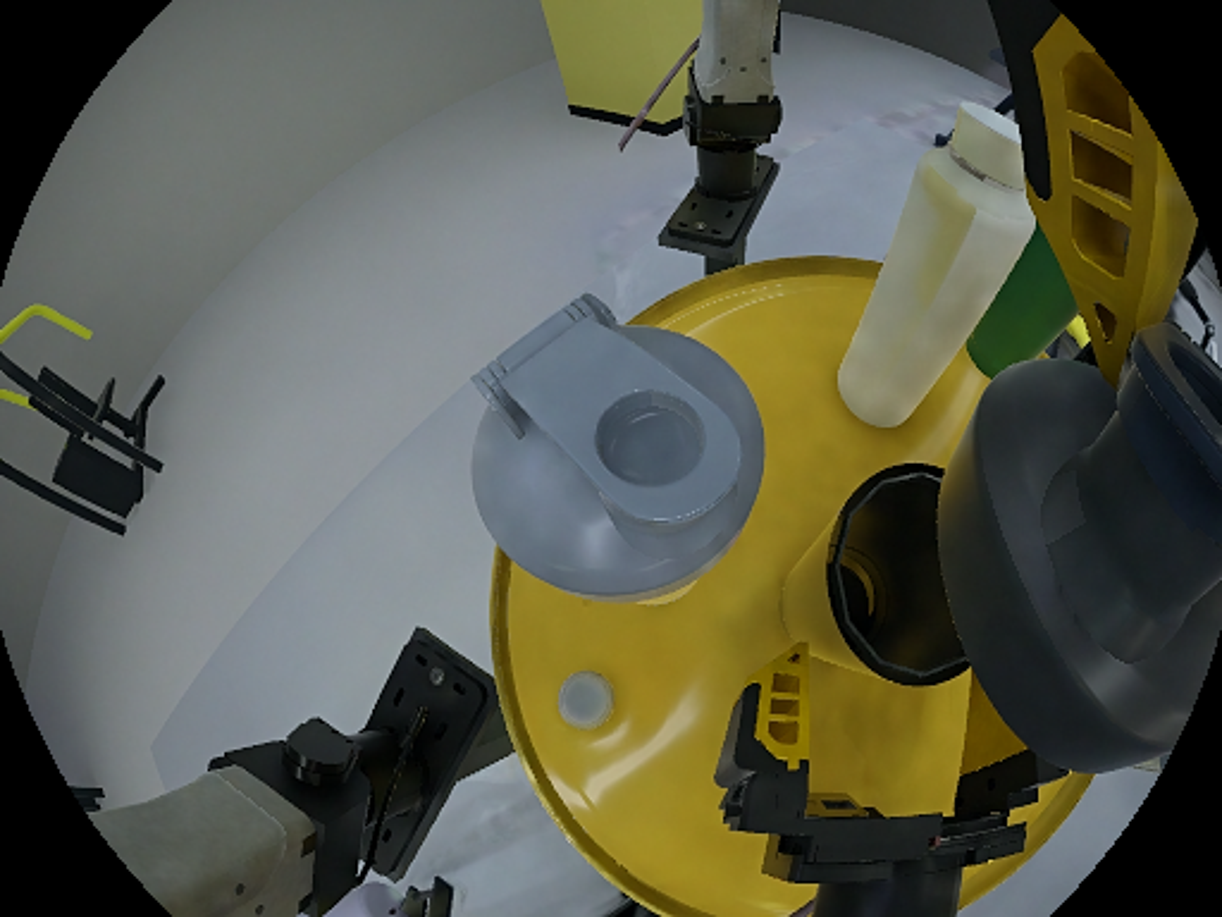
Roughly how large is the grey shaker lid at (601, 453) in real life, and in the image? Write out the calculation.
Actual span ≈ 7.7 cm
Edges: (489, 405), (749, 516)
Apparent span = √((749 - 489)² + (516 - 405)²) = 283 px
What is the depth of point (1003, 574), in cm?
4.5
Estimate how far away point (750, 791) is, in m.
0.10
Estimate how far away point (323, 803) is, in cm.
11.8
